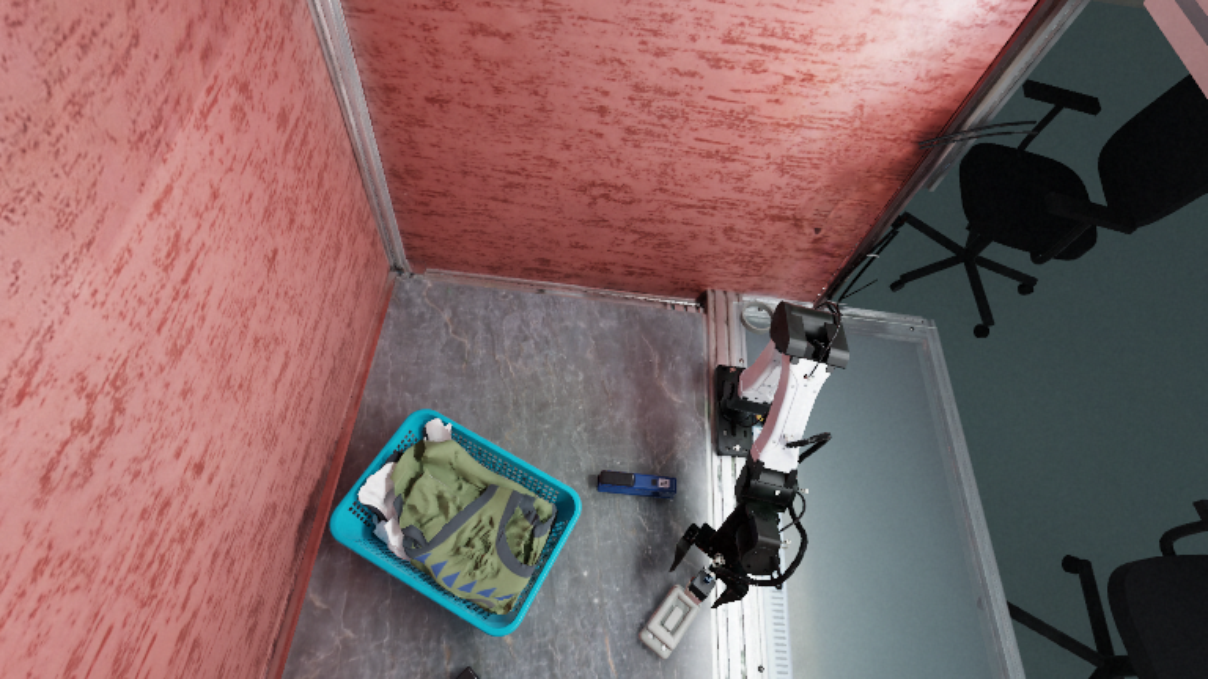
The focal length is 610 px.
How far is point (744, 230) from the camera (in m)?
1.27
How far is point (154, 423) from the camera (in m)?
0.61
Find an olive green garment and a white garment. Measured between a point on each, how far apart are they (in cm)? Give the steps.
Olive green garment: pixel (474, 554), depth ≈ 100.1 cm
White garment: pixel (386, 521), depth ≈ 105.1 cm
Difference in the image plane ≈ 16.7 cm
Depth difference = 105.1 - 100.1 = 5.0 cm
Straight-line distance = √(difference in the image plane² + depth difference²) = √(16.7² + 5.0²) = 17.4 cm
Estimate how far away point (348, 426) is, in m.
1.20
